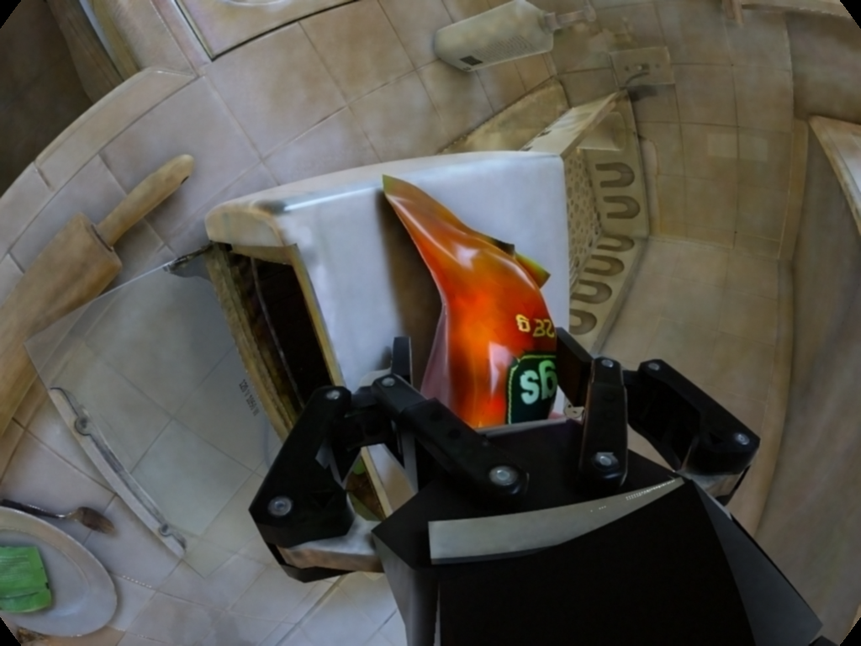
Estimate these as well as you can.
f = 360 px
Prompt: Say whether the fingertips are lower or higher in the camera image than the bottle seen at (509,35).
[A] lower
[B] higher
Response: [A]

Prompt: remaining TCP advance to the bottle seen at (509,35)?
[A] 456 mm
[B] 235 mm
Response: [B]

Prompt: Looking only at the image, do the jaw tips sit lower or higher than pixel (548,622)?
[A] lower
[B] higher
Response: [B]

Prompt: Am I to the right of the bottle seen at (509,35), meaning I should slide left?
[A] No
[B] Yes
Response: [A]

